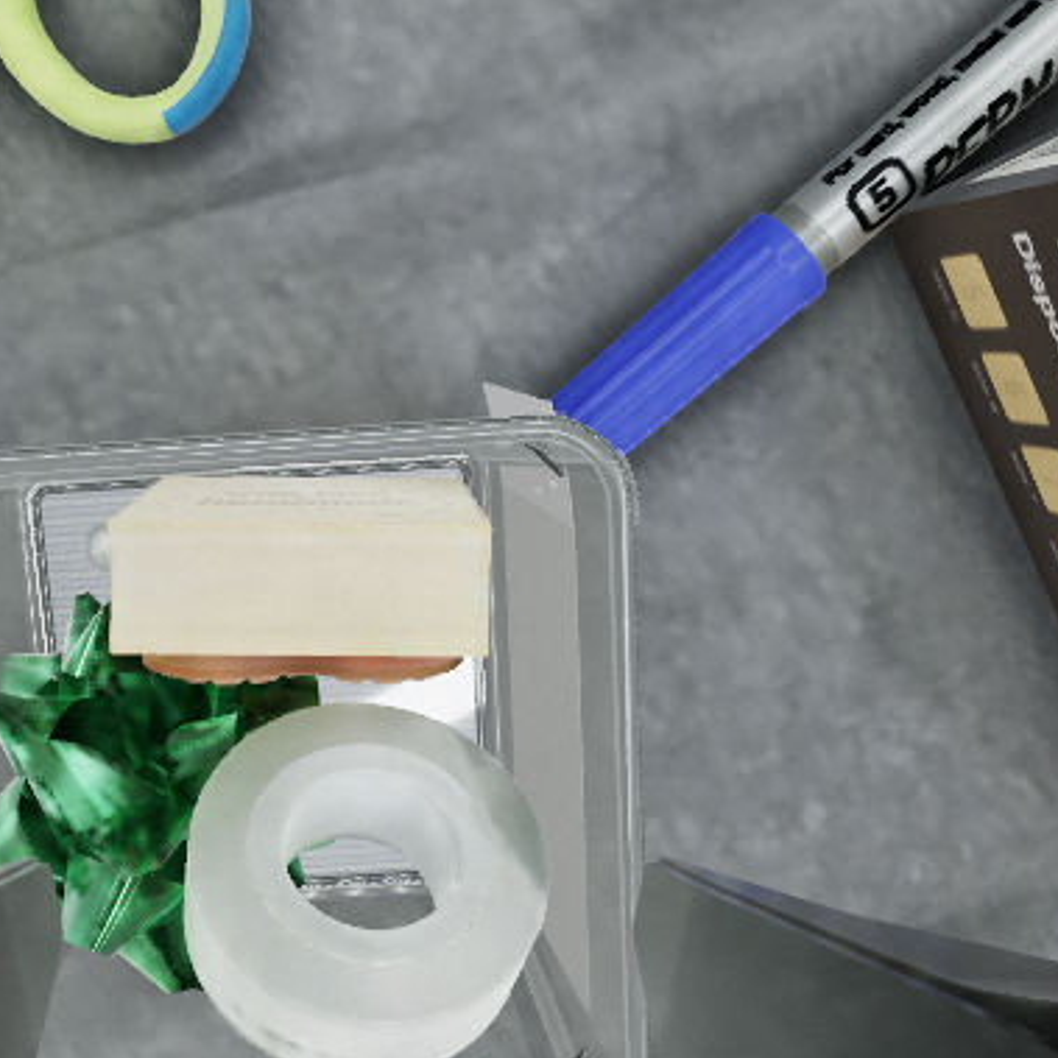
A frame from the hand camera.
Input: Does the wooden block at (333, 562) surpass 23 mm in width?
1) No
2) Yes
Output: 2)
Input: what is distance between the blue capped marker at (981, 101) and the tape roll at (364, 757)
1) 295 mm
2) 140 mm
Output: 2)
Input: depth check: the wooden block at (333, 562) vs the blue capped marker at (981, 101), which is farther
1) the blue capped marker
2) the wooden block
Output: 1)
